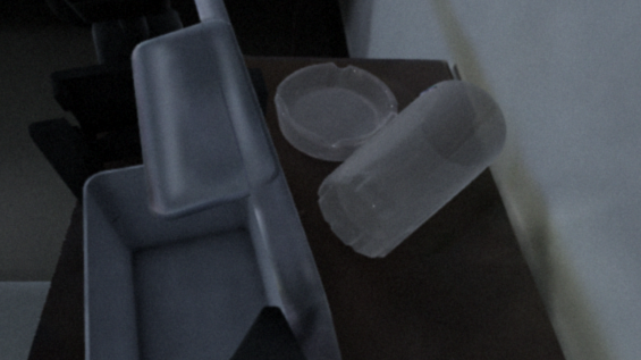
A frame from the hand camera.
<question>Is the clear cylindrical cup seen at 385,202 on the left or right of the gripper as seen in the photo? Tell me briefly.</question>
<answer>Right, as far as I can tell.</answer>
<question>Tell me the sideways distance I'd have to cover to line up with point 494,211. Tell me briefly.</question>
<answer>Roughly 0.162 meters right.</answer>
<question>Is the clear cylindrical cup seen at 385,202 beyond where the jaws end up after a 0.18 meters advance along their pointing direction? Return a boolean.</question>
<answer>False</answer>
<question>From the fingertips, how far forward (along the gripper axis) is point 494,211? Tell me briefly.</question>
<answer>Around 0.184 meters forward.</answer>
